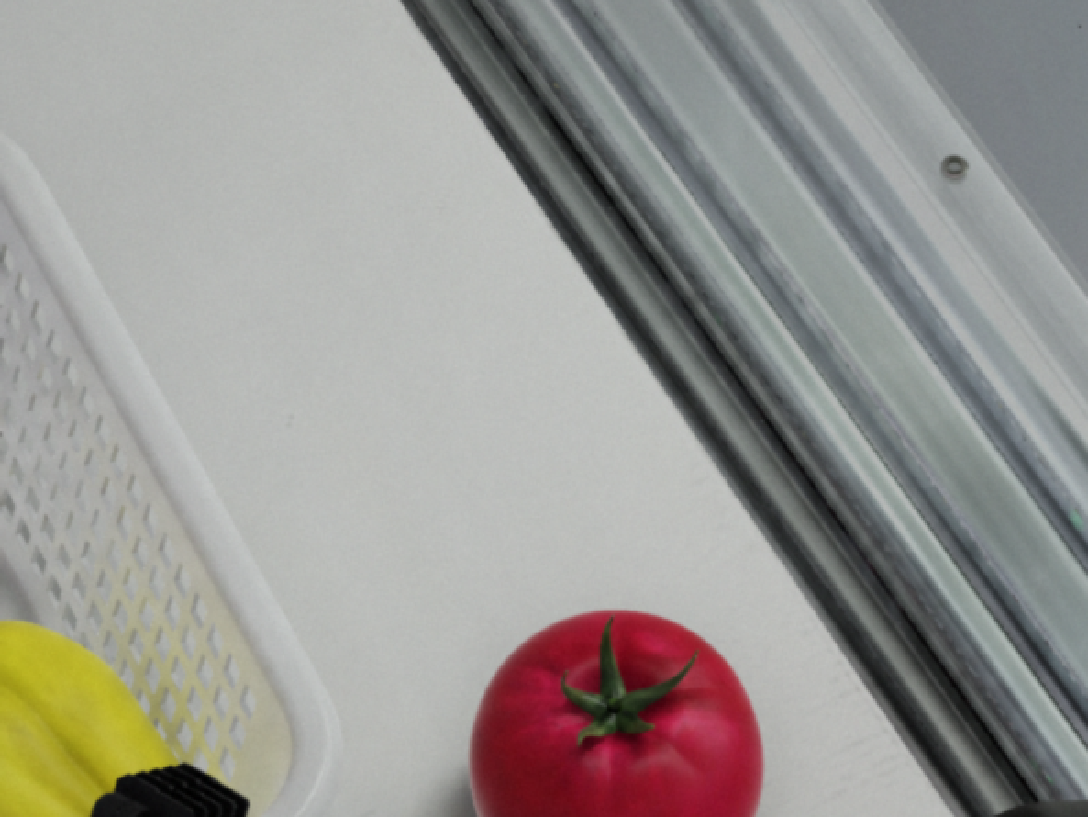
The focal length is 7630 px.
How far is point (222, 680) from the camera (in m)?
2.000
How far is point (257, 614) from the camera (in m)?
1.982
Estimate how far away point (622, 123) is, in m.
2.189
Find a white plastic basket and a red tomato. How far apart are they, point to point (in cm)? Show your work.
White plastic basket: pixel (298, 748), depth ~ 196.2 cm
Red tomato: pixel (621, 720), depth ~ 202.3 cm
Gap across the image ~ 8.1 cm
Depth gap = 202.3 - 196.2 = 6.1 cm
Straight-line distance = sqrt(gap across the image**2 + depth gap**2) = sqrt(8.1**2 + 6.1**2) = 10.1 cm
